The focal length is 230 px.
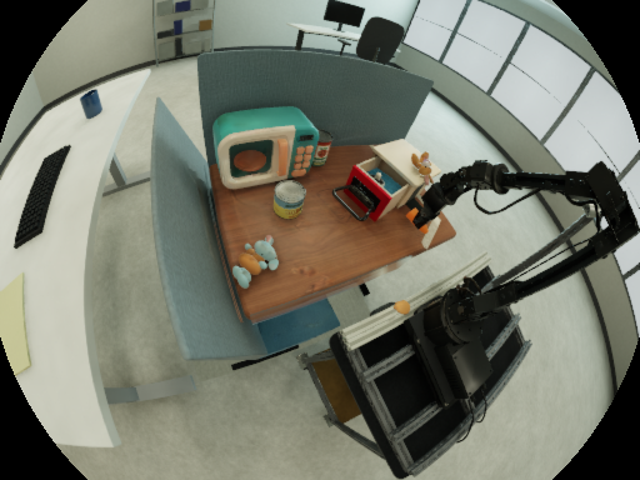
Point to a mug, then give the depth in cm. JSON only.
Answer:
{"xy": [94, 109], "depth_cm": 45.1}

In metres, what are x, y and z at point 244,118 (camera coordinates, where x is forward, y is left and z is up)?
(0.411, 0.156, 0.251)

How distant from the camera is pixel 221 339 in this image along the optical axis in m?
0.28

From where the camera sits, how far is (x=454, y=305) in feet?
1.00

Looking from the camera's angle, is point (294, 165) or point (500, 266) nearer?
point (294, 165)

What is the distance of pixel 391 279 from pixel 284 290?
0.96m

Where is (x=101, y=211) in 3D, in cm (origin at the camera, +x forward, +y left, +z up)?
(102.1, 143.1, 18.5)

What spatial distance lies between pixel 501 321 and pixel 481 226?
1.58 meters

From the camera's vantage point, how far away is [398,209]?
57.9cm

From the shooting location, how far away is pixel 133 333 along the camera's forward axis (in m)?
0.77

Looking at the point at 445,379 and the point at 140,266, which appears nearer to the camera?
the point at 445,379

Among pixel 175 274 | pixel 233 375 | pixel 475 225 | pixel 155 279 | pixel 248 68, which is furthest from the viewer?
pixel 475 225

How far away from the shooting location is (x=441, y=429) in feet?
1.02

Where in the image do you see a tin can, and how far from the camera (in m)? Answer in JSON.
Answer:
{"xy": [285, 206], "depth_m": 0.453}

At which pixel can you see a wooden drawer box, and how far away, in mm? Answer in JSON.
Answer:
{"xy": [410, 173], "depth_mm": 509}

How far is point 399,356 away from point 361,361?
0.226ft

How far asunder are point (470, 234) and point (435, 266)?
1.953 feet

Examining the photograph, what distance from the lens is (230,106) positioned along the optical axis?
42.4 centimetres

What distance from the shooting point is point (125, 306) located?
81.7 cm

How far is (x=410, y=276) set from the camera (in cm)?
126.4
